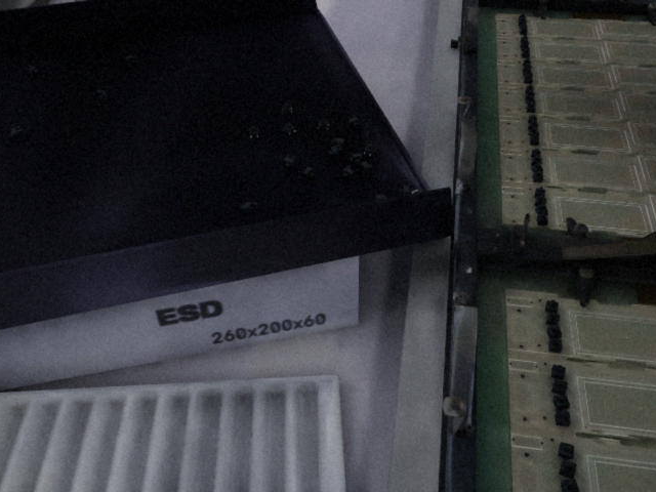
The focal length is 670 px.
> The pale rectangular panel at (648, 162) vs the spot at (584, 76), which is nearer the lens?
the pale rectangular panel at (648, 162)
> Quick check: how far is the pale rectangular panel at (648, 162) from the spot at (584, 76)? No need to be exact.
around 12 cm
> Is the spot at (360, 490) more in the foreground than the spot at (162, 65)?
yep
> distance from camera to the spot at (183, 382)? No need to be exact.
around 41 cm
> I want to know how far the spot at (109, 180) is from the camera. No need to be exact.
around 45 cm
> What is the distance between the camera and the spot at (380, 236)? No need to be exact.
around 38 cm
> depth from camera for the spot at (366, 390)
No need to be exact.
around 40 cm
